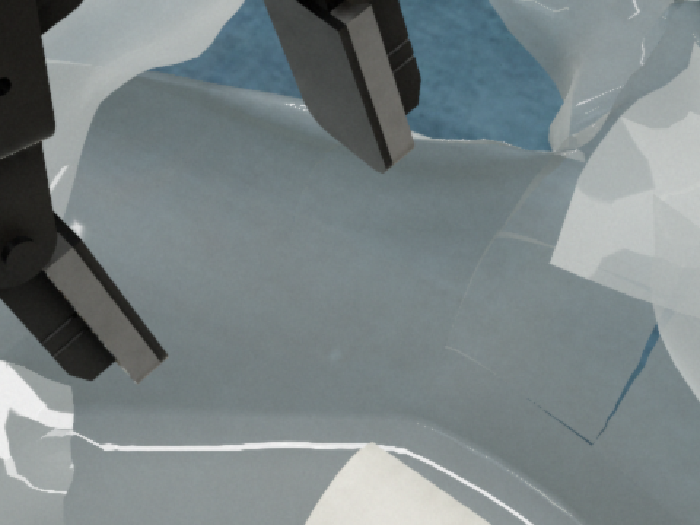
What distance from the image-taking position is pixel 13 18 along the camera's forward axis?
0.161 metres

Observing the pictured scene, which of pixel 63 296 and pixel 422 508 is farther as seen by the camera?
pixel 422 508

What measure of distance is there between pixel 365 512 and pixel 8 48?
0.757ft

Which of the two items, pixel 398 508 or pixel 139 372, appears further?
pixel 398 508

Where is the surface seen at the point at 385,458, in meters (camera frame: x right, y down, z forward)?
(0.010, 0.054, 0.384)

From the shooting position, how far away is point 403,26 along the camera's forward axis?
8.77 inches

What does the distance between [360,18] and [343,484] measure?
0.625 feet

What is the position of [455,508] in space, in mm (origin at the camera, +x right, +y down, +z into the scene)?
(28, 66, 378)

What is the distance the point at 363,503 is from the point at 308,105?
156mm

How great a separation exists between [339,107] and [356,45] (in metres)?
0.021

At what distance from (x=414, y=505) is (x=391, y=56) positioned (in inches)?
6.98

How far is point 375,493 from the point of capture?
0.373 metres

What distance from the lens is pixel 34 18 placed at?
16.3 cm

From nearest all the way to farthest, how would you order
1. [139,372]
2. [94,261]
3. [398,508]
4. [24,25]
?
[24,25], [94,261], [139,372], [398,508]

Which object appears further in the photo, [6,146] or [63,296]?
[63,296]

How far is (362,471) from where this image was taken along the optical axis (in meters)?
0.376

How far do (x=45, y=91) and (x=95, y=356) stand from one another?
6.1cm

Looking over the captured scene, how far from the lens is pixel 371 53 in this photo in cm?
21.5

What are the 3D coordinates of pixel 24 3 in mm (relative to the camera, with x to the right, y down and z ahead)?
(-37, -29, 161)

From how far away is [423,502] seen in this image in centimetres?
37.4

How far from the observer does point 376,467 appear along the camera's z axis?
37.9 centimetres

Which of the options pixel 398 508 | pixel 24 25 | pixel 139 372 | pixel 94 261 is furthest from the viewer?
pixel 398 508

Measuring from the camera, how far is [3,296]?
0.199m
